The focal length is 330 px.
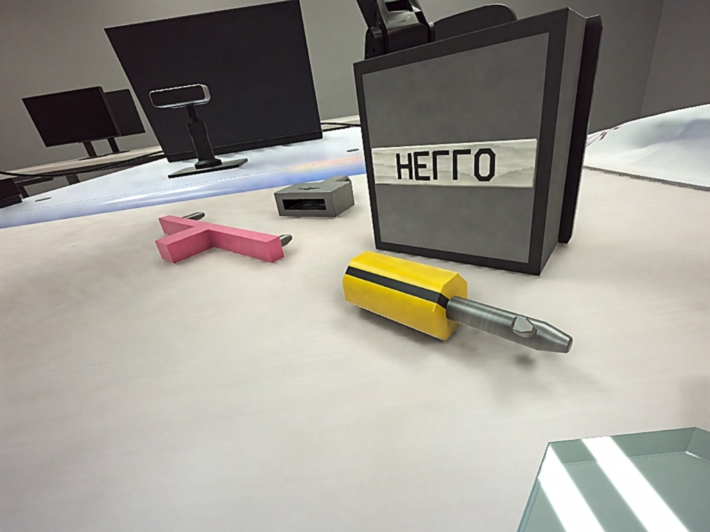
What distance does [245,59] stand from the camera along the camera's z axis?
697 mm

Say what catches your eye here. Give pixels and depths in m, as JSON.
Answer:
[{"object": "tie bar", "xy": [193, 243], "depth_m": 0.164}, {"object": "square black box", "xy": [463, 161], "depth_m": 0.102}, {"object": "grey block", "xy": [331, 193], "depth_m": 0.185}, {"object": "yellow cylinder", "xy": [405, 289], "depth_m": 0.081}]

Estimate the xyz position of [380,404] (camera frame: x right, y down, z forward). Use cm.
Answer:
(0.5, 2.8, 6.8)

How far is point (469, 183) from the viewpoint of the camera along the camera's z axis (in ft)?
0.340

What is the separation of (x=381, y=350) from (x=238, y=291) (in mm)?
65

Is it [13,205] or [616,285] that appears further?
[13,205]

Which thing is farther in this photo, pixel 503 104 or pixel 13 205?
pixel 13 205

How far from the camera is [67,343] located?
0.107 m

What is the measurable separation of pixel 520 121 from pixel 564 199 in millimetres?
40

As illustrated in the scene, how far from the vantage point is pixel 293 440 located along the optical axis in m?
0.063

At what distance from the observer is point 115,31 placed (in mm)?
643

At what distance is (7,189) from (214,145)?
397 millimetres

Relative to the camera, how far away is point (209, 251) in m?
0.170

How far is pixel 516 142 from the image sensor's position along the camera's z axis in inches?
3.58

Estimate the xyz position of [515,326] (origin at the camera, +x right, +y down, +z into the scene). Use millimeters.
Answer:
(31, 12, 64)

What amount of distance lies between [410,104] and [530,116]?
3.6cm

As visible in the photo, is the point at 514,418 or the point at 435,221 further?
the point at 435,221

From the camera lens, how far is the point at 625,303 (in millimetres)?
86
